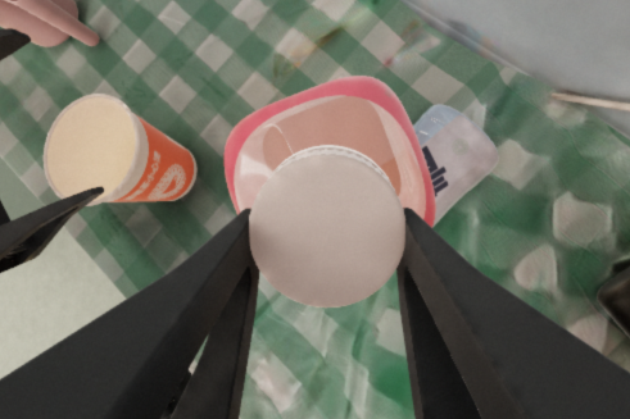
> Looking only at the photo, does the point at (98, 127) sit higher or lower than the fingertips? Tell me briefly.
The point at (98, 127) is higher in the photo.
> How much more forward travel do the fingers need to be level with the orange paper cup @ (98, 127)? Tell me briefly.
0.247 meters.
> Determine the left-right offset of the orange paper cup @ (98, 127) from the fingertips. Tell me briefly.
0.213 meters left or so.
